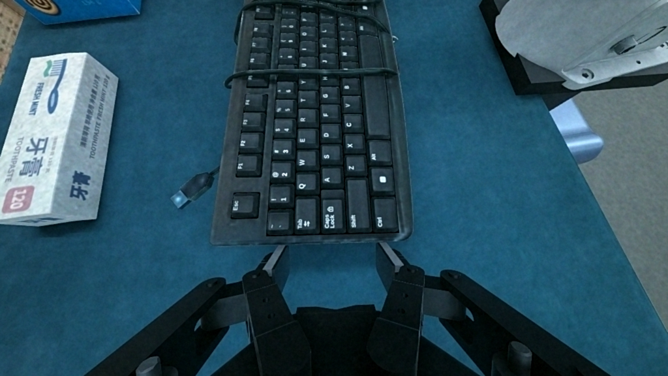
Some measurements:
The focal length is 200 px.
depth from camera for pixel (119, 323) about 18.9 cm
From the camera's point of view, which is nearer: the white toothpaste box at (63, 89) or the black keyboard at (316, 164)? the black keyboard
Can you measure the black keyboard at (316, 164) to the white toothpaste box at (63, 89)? about 30.1 cm
